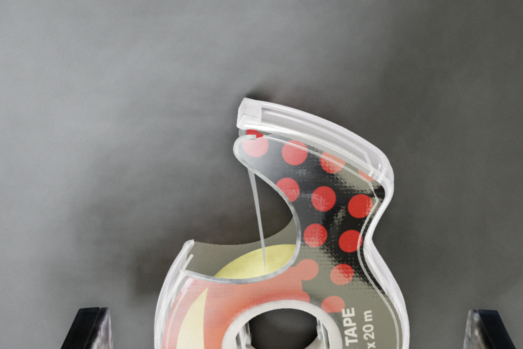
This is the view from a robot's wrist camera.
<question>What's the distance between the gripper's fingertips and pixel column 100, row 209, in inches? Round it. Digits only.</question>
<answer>2</answer>
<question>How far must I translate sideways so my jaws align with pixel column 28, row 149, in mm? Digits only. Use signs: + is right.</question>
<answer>-65</answer>
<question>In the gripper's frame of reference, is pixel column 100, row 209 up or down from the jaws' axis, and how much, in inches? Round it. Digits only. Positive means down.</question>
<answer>-1</answer>
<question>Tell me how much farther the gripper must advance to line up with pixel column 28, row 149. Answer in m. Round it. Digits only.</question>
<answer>0.01</answer>
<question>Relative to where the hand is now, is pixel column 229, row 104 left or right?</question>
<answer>left</answer>
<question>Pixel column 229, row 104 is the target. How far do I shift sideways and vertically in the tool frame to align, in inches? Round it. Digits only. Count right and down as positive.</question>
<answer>[-1, -2]</answer>
